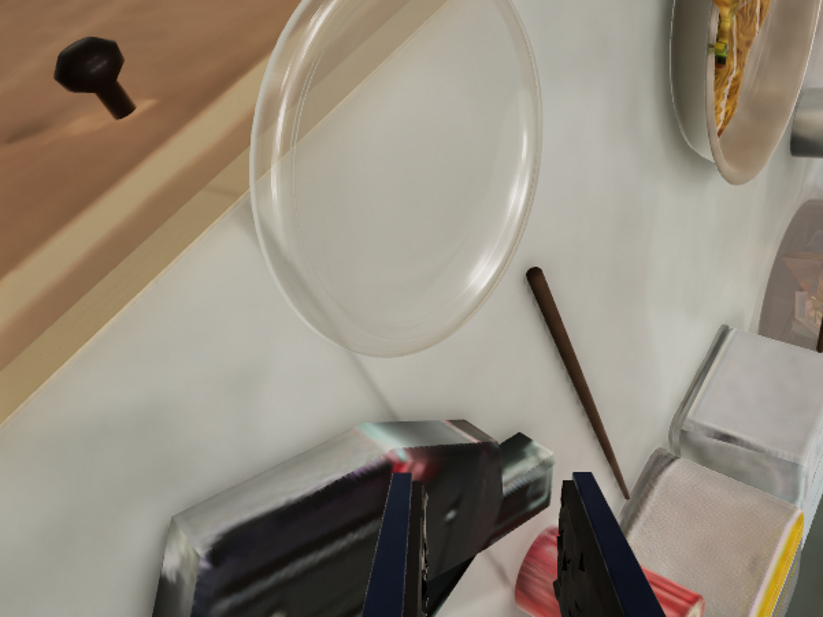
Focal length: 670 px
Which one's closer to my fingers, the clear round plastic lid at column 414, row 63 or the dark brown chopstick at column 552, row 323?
The clear round plastic lid.
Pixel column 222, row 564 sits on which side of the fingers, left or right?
Left.
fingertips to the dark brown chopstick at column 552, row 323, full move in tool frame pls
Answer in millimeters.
Right by 42 mm, down by 16 mm, forward by 183 mm.
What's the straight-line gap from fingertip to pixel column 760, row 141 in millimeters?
396 mm.
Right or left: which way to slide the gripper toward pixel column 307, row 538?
Left.
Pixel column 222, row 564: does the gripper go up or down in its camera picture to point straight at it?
Down.
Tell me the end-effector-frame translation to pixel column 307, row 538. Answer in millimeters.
Left by 47 mm, down by 39 mm, forward by 55 mm.
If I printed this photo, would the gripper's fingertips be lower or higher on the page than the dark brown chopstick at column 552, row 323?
Lower.
